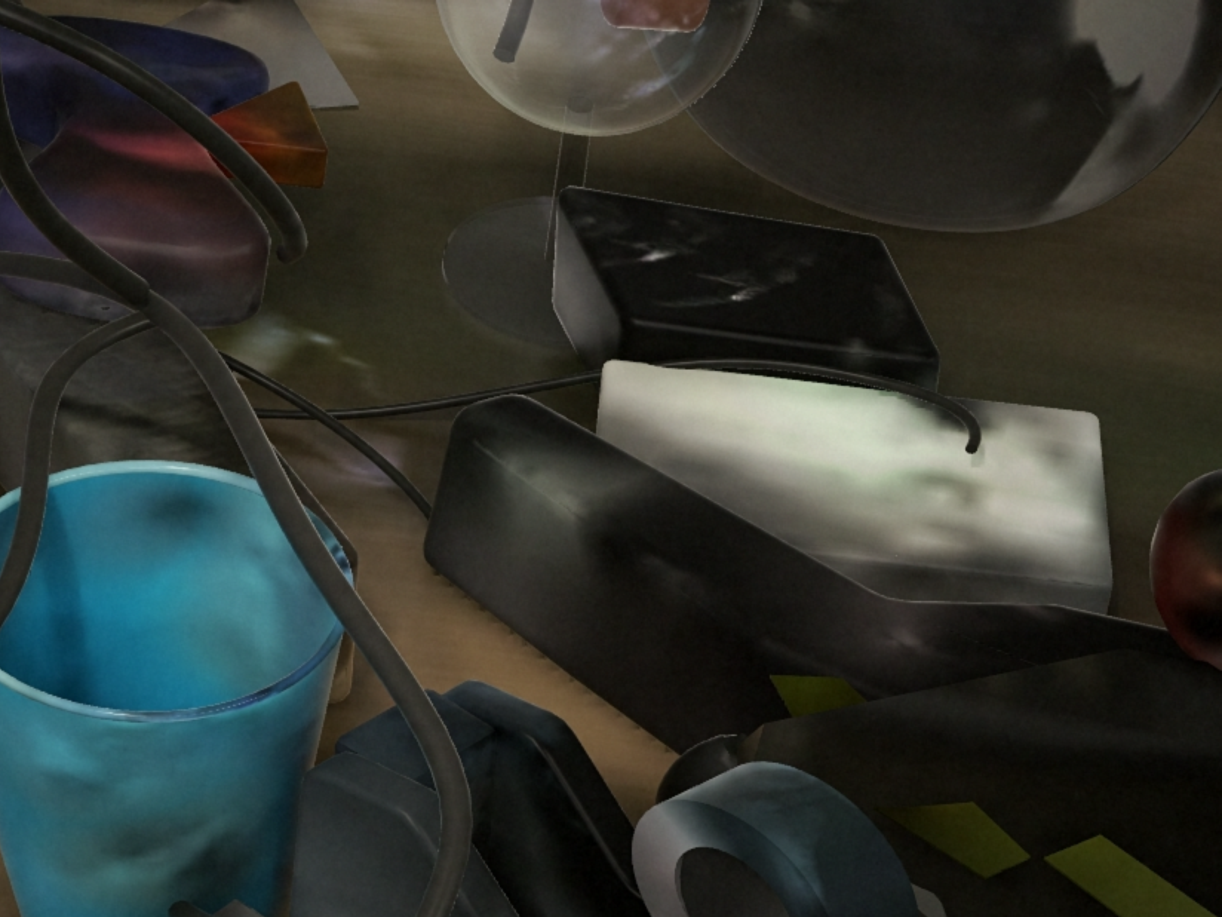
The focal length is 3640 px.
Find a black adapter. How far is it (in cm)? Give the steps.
Location: (755, 272)
Edges: (553, 277), (912, 298)
Size in the image = √((912 − 553)² + (298 − 277)²) = 360 px
True size ≈ 9.2 cm
Distance from the camera = focal length × true size ÷ size in the image = 3640 × 9.2 ÷ 360 = 93.0 cm
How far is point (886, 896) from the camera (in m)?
0.634
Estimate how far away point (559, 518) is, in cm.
80.7
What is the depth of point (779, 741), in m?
0.698
